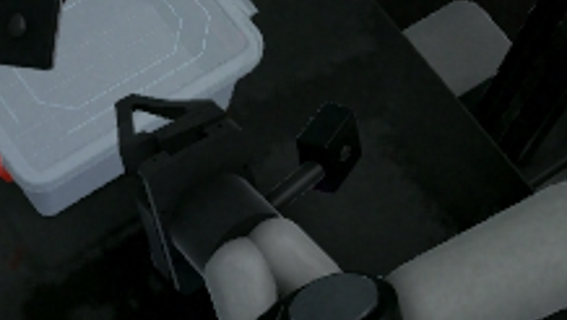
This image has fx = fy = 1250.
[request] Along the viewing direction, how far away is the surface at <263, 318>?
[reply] 68.5 centimetres.
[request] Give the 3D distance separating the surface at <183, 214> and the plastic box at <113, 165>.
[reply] 17.1 centimetres.
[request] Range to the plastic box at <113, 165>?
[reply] 88.4 centimetres.
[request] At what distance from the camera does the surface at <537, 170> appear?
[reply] 161.7 centimetres.
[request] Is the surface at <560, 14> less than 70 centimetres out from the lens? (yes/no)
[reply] No.
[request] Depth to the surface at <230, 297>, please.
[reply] 69.2 centimetres.
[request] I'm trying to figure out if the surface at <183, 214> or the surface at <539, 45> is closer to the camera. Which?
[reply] The surface at <183, 214>.
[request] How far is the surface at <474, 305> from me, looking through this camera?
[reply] 63.3 centimetres.
